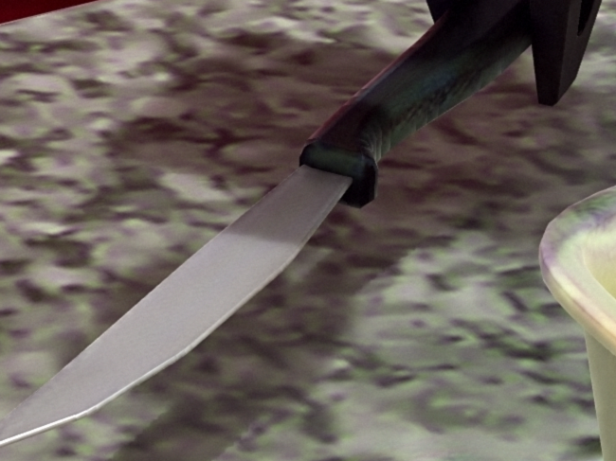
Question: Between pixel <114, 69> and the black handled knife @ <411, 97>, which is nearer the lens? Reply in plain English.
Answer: That's the black handled knife @ <411, 97>.

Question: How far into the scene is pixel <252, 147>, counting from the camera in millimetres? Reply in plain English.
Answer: Close to 632 millimetres.

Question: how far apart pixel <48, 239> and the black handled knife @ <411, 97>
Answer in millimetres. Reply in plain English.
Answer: It's about 84 millimetres.

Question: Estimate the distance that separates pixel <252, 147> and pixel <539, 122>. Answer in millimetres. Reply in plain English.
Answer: Around 62 millimetres.

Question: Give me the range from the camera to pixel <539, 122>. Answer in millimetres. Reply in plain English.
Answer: Looks like 642 millimetres.

